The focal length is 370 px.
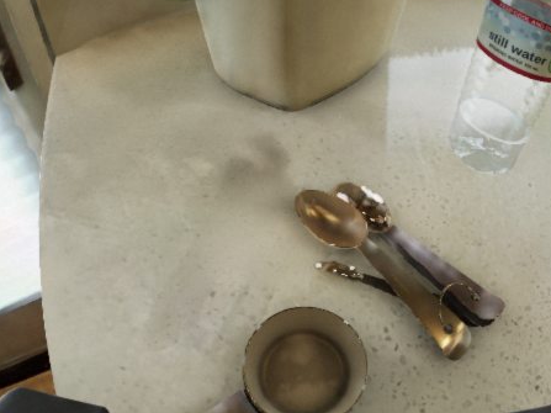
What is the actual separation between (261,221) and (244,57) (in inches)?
5.64

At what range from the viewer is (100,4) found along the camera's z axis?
0.432 m

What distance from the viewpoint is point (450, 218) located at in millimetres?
237

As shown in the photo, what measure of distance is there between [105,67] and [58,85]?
64 mm

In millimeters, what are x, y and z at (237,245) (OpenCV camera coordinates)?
(-24, 25, 230)

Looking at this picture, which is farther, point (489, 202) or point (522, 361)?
point (489, 202)

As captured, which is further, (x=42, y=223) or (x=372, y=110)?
(x=372, y=110)

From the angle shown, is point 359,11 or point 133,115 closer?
point 359,11

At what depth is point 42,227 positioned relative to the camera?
0.249 m

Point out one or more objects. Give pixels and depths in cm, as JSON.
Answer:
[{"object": "small metal measuring cup", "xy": [319, 377], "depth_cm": 16.9}, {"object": "measuring spoons", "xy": [354, 217], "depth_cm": 22.7}]

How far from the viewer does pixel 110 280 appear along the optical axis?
21.8 cm

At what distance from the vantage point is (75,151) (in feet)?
0.995

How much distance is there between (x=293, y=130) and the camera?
301 mm

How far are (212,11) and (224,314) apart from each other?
0.236 metres

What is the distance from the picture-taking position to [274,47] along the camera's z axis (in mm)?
259

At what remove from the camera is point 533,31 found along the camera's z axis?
162 millimetres

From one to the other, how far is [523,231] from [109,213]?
0.305 metres

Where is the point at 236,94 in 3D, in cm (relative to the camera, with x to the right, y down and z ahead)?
(-3.9, -10.7, 34.0)
